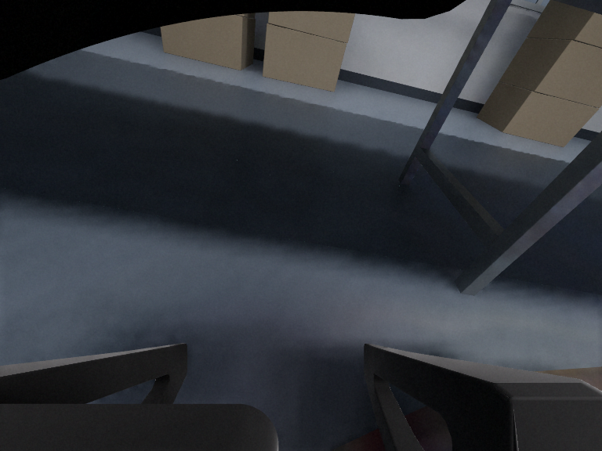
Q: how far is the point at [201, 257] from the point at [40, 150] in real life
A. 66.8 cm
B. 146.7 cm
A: A. 66.8 cm
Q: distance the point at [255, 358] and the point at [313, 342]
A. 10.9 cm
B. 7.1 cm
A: A. 10.9 cm
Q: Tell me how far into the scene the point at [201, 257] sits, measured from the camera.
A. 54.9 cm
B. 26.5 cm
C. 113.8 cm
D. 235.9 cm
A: A. 54.9 cm
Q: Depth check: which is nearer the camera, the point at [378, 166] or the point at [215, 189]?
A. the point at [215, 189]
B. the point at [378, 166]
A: A. the point at [215, 189]
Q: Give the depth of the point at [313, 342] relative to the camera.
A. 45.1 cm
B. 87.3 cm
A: A. 45.1 cm
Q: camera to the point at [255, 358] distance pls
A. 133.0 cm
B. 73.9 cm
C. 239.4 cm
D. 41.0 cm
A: D. 41.0 cm
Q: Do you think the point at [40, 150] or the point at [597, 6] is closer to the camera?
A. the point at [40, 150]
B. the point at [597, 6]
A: A. the point at [40, 150]
